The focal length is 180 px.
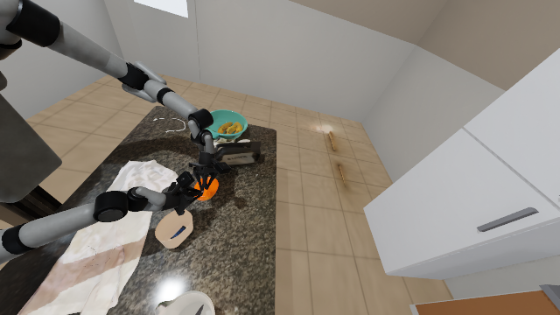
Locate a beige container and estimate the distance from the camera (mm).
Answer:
(171, 222), 668 mm

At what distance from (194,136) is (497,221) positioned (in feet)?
4.903

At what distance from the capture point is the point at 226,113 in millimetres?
1186

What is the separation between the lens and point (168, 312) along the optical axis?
45.0 centimetres

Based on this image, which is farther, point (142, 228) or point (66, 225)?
point (142, 228)

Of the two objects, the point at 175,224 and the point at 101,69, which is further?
the point at 175,224

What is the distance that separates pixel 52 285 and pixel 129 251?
6.95 inches

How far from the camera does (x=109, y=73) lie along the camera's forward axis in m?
0.560

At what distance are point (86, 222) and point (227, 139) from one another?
701mm

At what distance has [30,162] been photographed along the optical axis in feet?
1.678

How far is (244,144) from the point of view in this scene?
0.929 m

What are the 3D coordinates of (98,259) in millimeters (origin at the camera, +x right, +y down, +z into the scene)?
(-597, 335, 578)

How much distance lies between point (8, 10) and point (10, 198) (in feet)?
1.550

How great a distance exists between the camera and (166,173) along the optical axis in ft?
2.743

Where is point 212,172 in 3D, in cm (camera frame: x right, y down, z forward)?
(-25.6, 5.8, 66.3)

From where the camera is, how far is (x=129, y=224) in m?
0.665

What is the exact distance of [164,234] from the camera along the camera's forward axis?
0.658 metres

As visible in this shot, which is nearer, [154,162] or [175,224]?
[175,224]
